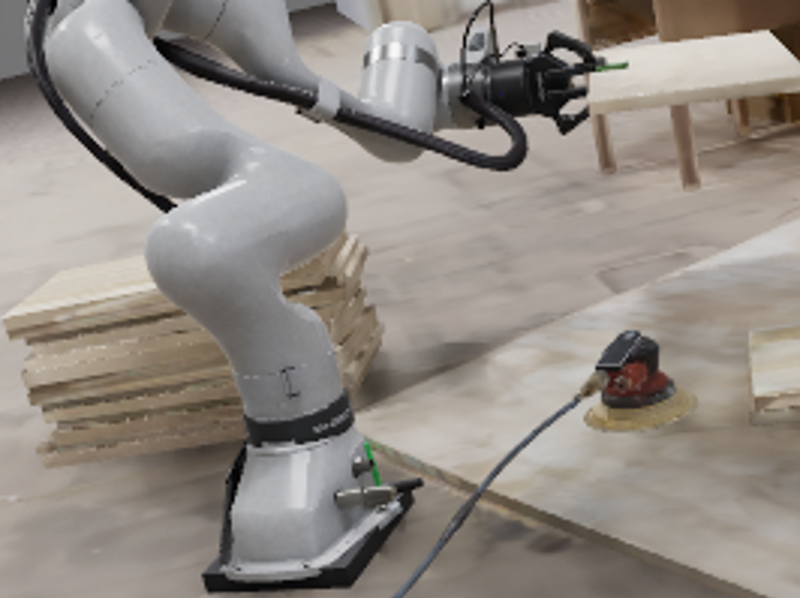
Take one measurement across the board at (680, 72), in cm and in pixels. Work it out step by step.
Real size ≈ 24.4 cm
Edges: (590, 83), (796, 59)
Apparent size = √((796 - 590)² + (83 - 59)²) = 207 px
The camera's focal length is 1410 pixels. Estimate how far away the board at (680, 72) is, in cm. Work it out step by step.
Depth = focal length × real size / apparent size = 1410 × 24.4 / 207 = 166.2 cm
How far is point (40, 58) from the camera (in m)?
1.496
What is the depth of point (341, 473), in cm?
150.4
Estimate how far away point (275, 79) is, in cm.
168.3
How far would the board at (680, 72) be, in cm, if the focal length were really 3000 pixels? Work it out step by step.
Depth = focal length × real size / apparent size = 3000 × 24.4 / 207 = 353.6 cm
